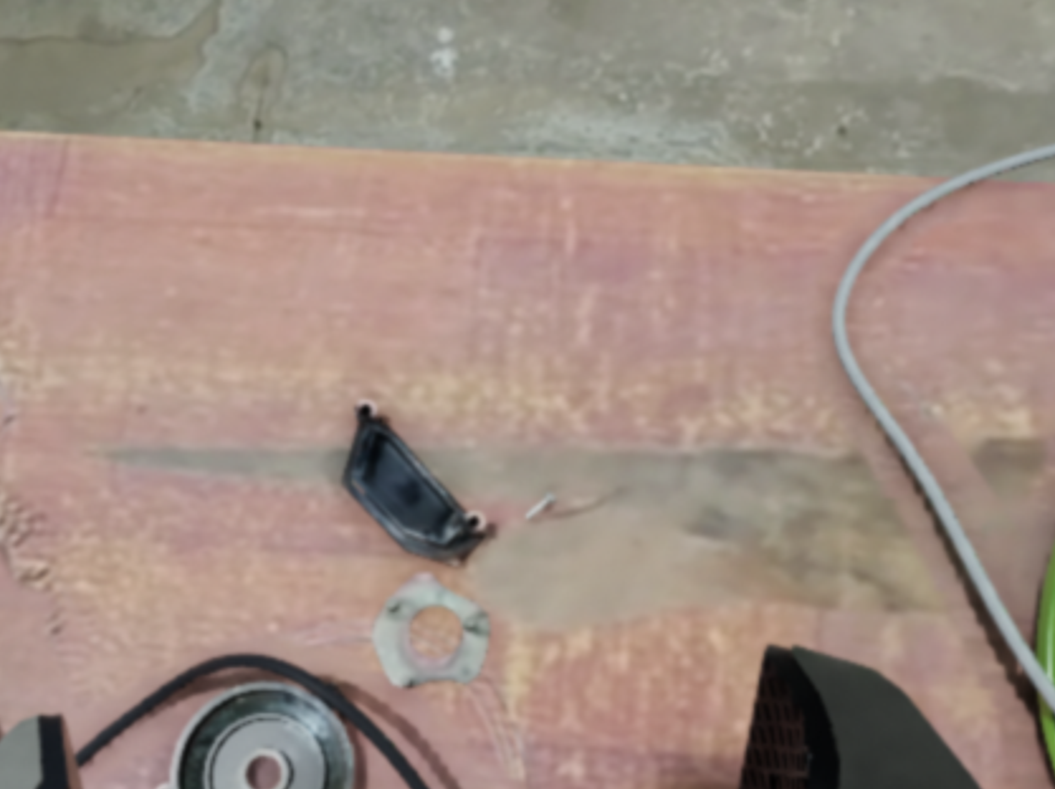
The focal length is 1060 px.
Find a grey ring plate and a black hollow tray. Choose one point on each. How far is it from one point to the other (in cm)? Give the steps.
Grey ring plate: at (393, 656), depth ≈ 35.0 cm
Black hollow tray: at (441, 522), depth ≈ 35.8 cm
Offset across the image ≈ 4.7 cm
Depth offset = 35.8 − 35.0 = 0.8 cm
Distance = √(offset across the image² + depth offset²) = √(4.7² + 0.8²) = 4.8 cm
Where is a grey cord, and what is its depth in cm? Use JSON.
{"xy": [1033, 668], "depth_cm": 31.2}
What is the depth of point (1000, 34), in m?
1.22
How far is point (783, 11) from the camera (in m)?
1.23
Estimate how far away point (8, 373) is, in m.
0.38
